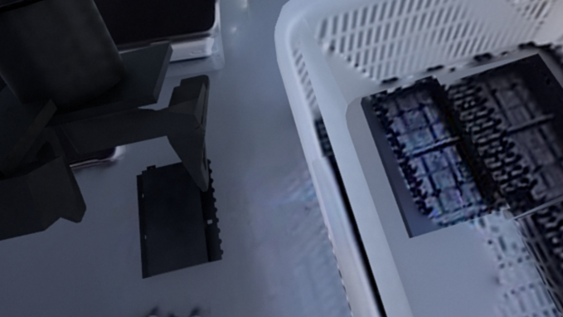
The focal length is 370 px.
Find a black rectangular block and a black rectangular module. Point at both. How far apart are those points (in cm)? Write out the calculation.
Black rectangular block: pixel (182, 204), depth ≈ 32.8 cm
Black rectangular module: pixel (513, 138), depth ≈ 32.8 cm
Gap across the image ≈ 29.5 cm
Depth gap = 32.8 - 32.8 = 0.0 cm
Distance = √(gap across the image² + depth gap²) = √(29.5² + 0.0²) = 29.5 cm
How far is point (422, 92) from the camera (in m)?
0.350
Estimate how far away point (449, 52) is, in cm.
34.8
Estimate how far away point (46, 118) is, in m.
0.170
